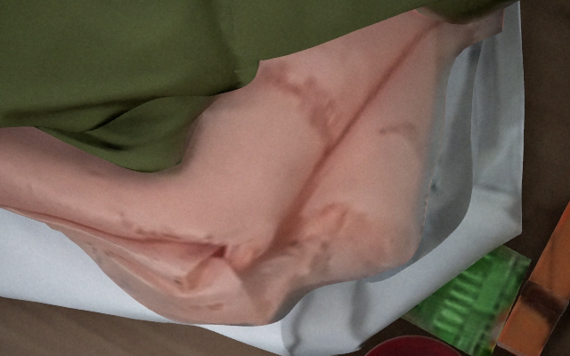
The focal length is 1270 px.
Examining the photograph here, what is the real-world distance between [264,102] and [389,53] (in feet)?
0.139

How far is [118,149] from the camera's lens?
31.6 centimetres

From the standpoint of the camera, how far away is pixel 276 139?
33.6 cm

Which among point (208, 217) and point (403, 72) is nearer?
point (208, 217)

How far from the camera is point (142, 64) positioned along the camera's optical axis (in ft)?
0.853

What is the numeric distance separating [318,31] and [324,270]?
0.415 feet

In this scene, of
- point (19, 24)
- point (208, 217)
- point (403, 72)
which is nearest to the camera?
point (19, 24)

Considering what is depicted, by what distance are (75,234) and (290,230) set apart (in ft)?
0.209

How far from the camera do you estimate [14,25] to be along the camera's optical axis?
0.254 m

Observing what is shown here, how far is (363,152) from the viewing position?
0.361 m

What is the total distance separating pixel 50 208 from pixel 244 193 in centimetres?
5.5

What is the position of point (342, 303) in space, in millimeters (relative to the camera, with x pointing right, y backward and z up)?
(18, -410, -41)

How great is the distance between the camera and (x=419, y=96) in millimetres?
361

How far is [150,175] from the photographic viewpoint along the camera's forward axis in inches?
13.00

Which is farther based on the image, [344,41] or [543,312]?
[543,312]

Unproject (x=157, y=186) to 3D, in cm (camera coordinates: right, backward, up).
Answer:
(-3.3, -33.0, -0.2)

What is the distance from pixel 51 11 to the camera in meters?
0.253

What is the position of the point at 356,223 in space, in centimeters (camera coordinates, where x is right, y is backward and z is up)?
(2.1, -36.6, -1.3)

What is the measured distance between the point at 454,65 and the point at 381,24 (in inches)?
1.86

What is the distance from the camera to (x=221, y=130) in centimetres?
32.8

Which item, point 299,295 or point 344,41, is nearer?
point 344,41

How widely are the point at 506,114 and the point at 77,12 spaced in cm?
21.2

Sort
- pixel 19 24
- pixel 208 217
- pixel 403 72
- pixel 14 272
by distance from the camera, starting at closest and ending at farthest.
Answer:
pixel 19 24 → pixel 208 217 → pixel 403 72 → pixel 14 272
